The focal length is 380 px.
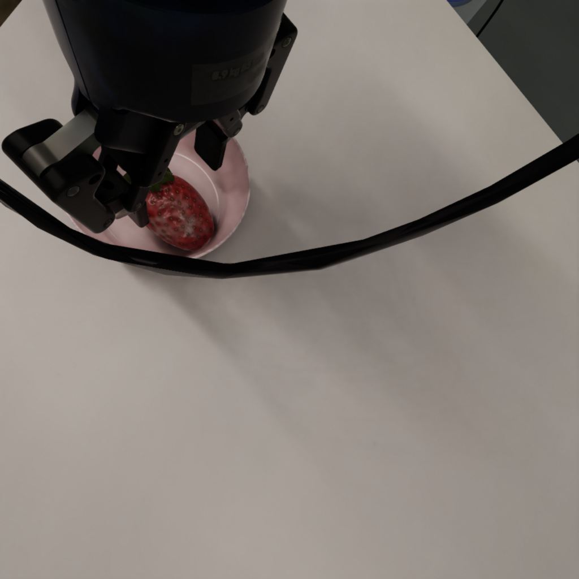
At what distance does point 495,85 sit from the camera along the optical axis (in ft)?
1.351

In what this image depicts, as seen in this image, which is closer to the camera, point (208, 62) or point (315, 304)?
point (208, 62)

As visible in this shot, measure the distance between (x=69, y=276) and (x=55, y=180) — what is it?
0.144 metres

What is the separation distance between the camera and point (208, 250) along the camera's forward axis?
24.7 cm

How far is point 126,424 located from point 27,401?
61mm

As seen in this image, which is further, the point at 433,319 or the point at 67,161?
the point at 433,319

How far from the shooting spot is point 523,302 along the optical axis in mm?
365

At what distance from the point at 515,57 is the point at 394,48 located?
5.228ft

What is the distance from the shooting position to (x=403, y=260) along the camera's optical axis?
338 millimetres

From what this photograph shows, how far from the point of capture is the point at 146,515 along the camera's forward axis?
0.249 meters

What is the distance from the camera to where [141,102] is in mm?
125

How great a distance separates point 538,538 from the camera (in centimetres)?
32.1

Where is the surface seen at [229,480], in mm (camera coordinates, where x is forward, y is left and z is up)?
(266, 42, -132)

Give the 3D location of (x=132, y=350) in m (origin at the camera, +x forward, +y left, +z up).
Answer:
(0.266, 0.109, -0.042)

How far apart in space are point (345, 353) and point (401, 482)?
108mm

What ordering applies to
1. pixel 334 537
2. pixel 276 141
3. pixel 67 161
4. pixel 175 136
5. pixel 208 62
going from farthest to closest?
pixel 276 141, pixel 334 537, pixel 175 136, pixel 67 161, pixel 208 62

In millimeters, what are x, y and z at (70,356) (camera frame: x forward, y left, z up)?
(255, 145, -44)

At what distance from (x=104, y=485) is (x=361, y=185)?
11.81 inches

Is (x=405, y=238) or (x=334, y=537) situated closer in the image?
(x=405, y=238)

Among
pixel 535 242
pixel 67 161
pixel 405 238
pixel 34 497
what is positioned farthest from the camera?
pixel 535 242

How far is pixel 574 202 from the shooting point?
40.9 cm

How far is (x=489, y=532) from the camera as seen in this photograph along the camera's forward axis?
31.0 centimetres

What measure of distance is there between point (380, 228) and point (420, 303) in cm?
7.4
